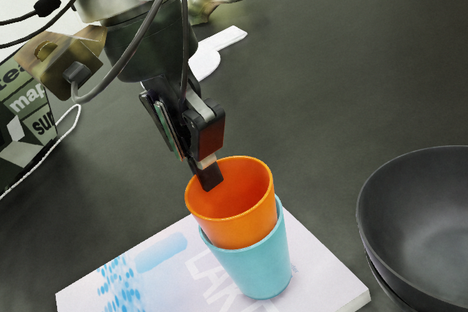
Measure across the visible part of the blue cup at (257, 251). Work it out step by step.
Physical size ≈ 6.3 cm
Endpoints: (222, 266), (287, 240)
Size in the image = √((287 − 222)² + (266 − 240)²) = 70 px
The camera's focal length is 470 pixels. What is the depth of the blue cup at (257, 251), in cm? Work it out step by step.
Distance = focal length × physical size / size in the image = 470 × 6.3 / 70 = 42.3 cm
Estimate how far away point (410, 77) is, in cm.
68.6
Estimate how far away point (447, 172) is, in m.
0.438
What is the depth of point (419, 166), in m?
0.442
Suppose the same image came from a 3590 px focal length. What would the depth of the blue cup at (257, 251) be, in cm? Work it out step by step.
Distance = focal length × physical size / size in the image = 3590 × 6.3 / 70 = 323.1 cm
